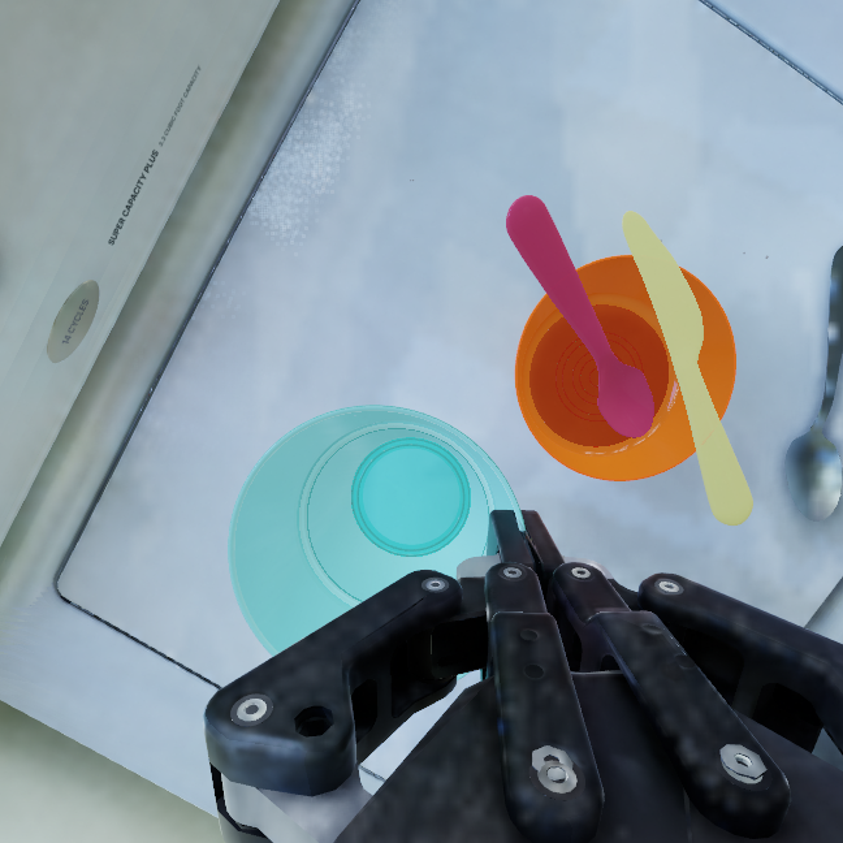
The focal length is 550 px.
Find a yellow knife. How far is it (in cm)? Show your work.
Position in the image: (656, 266)
Endpoints: (645, 221), (741, 522)
Size in the image = √((741 − 645)² + (522 − 221)²) = 316 px
Physical size ≈ 16.7 cm
Distance = focal length × physical size ÷ size in the image = 550 × 16.7 ÷ 316 = 29.1 cm
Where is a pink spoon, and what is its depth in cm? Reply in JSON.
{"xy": [539, 236], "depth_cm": 26.6}
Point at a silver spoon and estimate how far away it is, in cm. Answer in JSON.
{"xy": [815, 489], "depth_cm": 34.1}
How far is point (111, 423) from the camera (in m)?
0.341
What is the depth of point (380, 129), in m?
0.320
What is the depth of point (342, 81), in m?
0.315
